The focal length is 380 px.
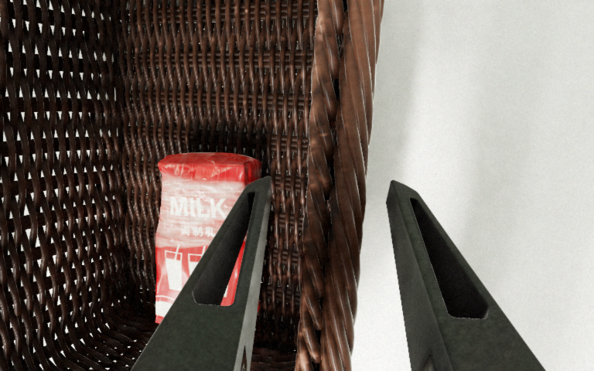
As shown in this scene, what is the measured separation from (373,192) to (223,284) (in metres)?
0.116

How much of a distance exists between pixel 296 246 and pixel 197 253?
0.053 m

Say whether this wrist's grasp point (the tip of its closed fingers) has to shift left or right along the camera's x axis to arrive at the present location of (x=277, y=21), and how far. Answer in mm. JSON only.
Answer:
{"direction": "left", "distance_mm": 20}

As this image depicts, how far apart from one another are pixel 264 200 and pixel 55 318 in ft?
0.580

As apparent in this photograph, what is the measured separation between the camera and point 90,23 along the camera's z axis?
20.5 cm

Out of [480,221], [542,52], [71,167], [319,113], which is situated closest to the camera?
[319,113]

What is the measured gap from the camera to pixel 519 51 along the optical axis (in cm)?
16.5

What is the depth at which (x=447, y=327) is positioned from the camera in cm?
7.4

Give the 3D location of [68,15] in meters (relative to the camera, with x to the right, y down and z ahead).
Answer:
(-0.117, -0.087, 0.194)

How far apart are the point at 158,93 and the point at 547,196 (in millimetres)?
204

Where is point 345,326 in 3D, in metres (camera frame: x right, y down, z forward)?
(0.013, 0.038, 0.104)

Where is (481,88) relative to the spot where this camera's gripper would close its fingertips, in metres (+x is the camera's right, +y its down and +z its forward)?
(0.073, -0.047, 0.048)

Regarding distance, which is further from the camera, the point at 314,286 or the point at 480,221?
the point at 480,221

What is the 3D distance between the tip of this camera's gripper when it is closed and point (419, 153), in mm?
81

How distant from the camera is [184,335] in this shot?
0.227ft

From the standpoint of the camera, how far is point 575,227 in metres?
0.169

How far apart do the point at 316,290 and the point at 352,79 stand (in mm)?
56

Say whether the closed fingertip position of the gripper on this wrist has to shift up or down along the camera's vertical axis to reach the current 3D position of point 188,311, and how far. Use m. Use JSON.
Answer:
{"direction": "down", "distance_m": 0.021}

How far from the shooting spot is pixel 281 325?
0.219 metres

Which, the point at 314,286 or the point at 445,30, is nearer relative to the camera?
the point at 314,286

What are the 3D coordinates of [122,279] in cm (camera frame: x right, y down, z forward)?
(-11.3, 6.1, 24.8)

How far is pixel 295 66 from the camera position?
0.618 ft

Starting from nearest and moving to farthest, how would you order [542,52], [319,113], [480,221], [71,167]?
[319,113]
[542,52]
[480,221]
[71,167]

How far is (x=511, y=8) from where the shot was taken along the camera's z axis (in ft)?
0.535

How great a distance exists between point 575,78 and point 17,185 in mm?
262

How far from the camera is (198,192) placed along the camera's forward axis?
0.181 meters
